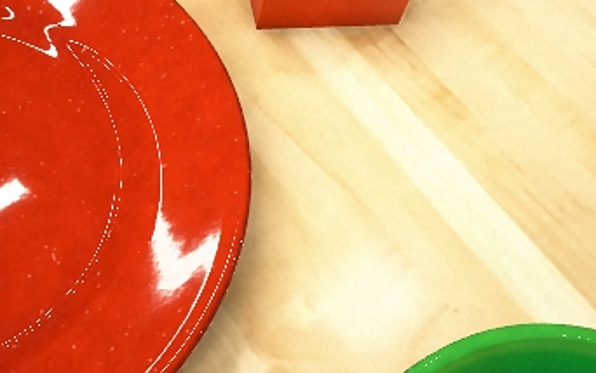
**So how far away from us is the spot at pixel (220, 154) in this picture? Report lengths in millimeters. Format: JSON**
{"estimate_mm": 292}

**The spot at pixel (548, 91): how much farther than the spot at pixel (311, 279)? Report lengths in millimeters. Format: JSON**
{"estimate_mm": 77}

**What's the depth of the spot at pixel (448, 136) in this frame? Report lengths in millimeters. Format: JSON**
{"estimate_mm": 351}

**How far into the scene is the spot at pixel (502, 189), counting from the camera? Report lengths in millimeters. Format: JSON**
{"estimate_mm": 343}

**Not the pixel distance, the real one: how far is the spot at pixel (502, 189) from the spot at pixel (448, 136)? Report lengths in millimeters. Format: JSON**
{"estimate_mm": 34}

**Compute the norm of the vector from the spot at pixel (220, 154) to the spot at pixel (548, 91). Report lengths in millimeters. Format: JSON**
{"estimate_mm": 181}

